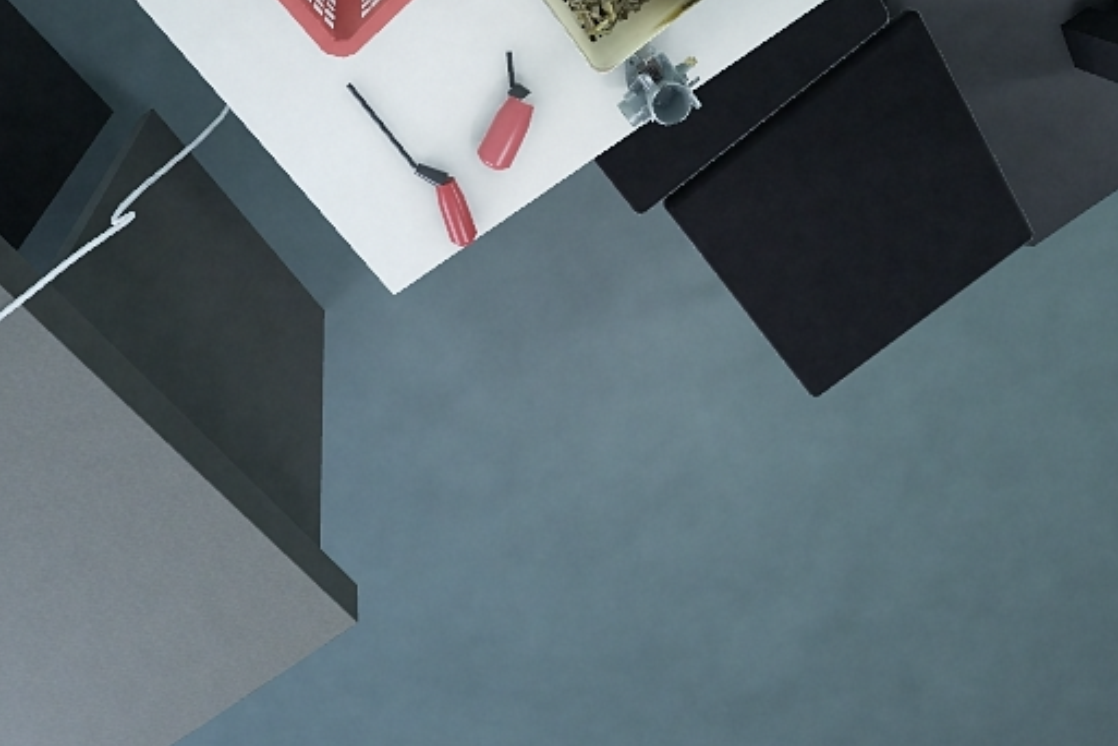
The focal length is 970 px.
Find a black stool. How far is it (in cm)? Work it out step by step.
Position in the image: (857, 177)
Edges: (737, 303), (973, 119)
Apparent size = √((973 - 737)² + (303 - 119)²) = 299 px
Actual size ≈ 41.5 cm
Depth = focal length × actual size / apparent size = 970 × 41.5 / 299 = 134.6 cm
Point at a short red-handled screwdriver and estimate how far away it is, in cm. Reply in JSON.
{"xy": [508, 114], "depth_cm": 82.6}
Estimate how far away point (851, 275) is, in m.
1.422
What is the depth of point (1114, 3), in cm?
150.3
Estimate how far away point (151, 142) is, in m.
1.404
